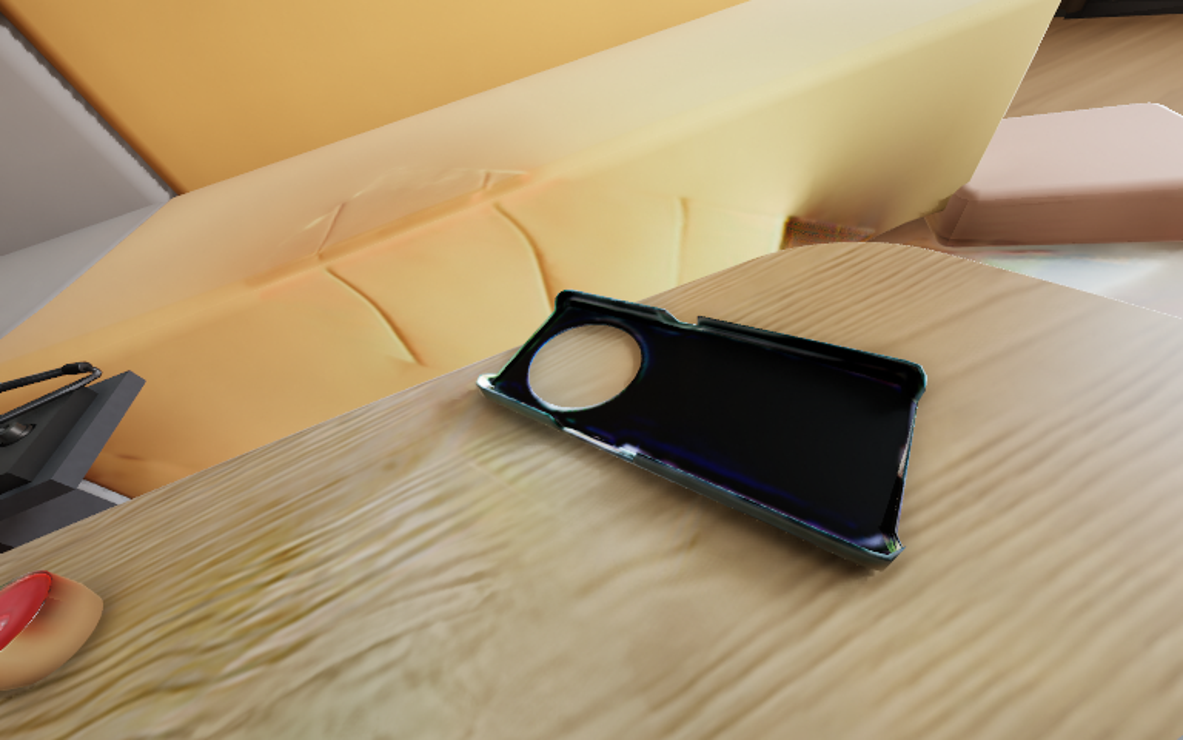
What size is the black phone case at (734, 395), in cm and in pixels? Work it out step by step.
Real size ≈ 16.5 cm
Endpoints: (551, 314), (907, 472)
Size in the image = √((907 - 551)² + (472 - 314)²) = 389 px
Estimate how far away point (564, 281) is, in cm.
53.1
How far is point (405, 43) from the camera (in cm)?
78.9
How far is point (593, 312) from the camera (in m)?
0.212
